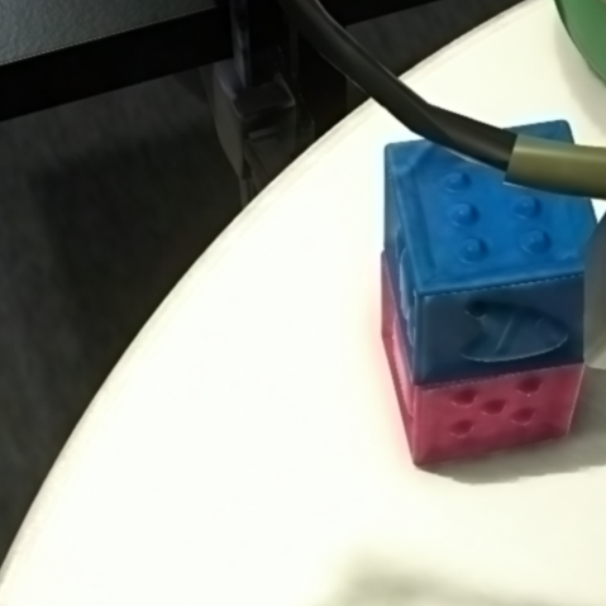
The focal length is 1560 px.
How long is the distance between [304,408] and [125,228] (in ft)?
4.54

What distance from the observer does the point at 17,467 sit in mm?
1724

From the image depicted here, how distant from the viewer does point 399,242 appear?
467 millimetres

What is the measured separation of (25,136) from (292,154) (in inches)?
49.12

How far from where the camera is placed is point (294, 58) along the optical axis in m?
0.75

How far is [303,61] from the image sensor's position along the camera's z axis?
1156 mm

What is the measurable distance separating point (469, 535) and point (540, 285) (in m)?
0.10

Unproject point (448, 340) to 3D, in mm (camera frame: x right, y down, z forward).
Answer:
(43, 11, 456)

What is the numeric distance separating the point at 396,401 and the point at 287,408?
0.04 metres

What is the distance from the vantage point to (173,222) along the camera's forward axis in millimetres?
1896

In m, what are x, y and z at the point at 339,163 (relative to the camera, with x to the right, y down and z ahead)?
(0.014, -0.052, 0.588)

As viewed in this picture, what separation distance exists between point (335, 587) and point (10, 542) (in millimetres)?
1234

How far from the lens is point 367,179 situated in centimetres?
58.3

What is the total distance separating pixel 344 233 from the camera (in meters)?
0.57

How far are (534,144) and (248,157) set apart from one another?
54.8cm

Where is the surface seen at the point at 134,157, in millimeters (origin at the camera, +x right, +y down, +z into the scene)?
(-208, -180, 1952)

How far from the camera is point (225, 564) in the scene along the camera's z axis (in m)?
0.50

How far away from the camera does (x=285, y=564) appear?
500 millimetres
